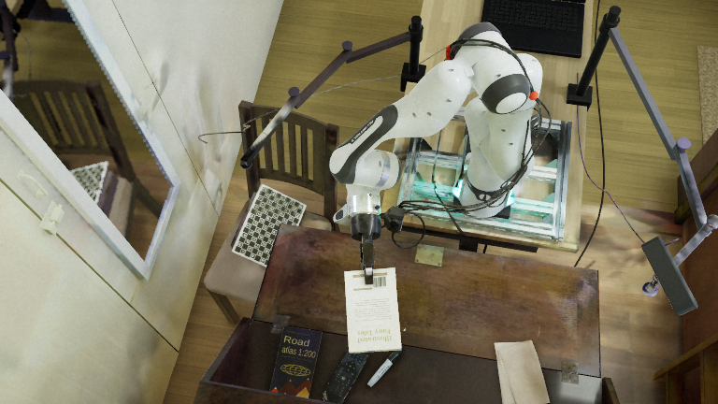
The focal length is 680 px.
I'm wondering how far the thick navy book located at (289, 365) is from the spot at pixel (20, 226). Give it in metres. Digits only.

0.75

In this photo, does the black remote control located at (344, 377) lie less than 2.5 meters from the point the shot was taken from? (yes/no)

Yes

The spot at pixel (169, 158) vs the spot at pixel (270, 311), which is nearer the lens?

spot at pixel (270, 311)

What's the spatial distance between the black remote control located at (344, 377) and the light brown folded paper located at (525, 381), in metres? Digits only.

0.48

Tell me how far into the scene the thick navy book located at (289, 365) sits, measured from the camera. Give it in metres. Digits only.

1.83

